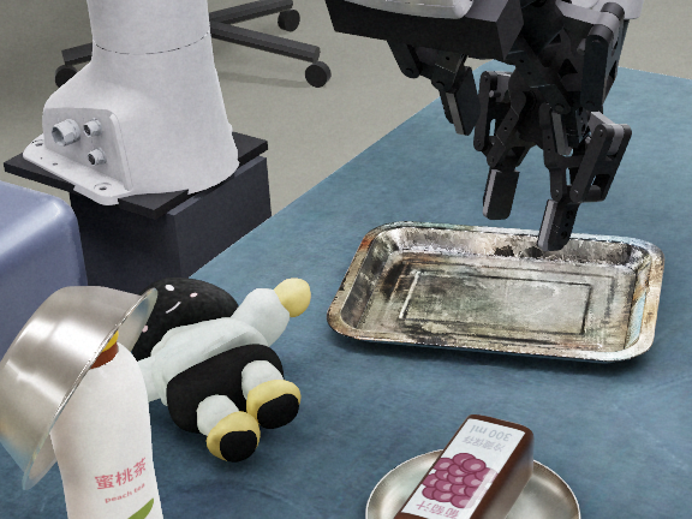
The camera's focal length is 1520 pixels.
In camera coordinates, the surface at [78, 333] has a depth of 2.7 ft.
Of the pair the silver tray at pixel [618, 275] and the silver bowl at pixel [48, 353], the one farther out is the silver tray.
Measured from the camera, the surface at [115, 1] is 4.5 ft away.
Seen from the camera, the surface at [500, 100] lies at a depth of 3.7 ft.
